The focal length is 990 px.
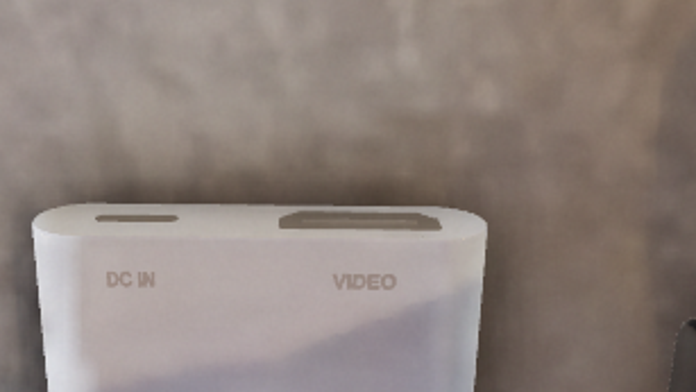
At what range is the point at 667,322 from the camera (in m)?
0.092

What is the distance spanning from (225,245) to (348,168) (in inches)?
0.56

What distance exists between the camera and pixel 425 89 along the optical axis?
85 millimetres

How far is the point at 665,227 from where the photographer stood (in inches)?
3.51

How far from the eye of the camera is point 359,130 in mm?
85

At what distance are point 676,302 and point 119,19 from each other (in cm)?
5.5

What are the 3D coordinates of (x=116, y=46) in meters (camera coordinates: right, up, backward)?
(-0.019, 0.012, -0.082)

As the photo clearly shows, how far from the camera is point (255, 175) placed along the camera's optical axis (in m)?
0.086

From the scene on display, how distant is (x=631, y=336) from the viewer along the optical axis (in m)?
0.092

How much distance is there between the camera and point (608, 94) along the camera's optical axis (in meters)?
0.085

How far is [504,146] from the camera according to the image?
0.283 ft

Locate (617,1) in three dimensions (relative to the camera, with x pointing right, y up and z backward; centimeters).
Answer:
(2.2, 1.6, -8.3)

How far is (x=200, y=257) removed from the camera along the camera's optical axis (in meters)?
0.079

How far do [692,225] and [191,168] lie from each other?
1.75 inches

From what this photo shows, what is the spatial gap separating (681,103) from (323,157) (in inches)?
1.21

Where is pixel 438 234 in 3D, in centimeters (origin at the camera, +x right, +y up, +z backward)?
(0.7, -0.3, -8.0)
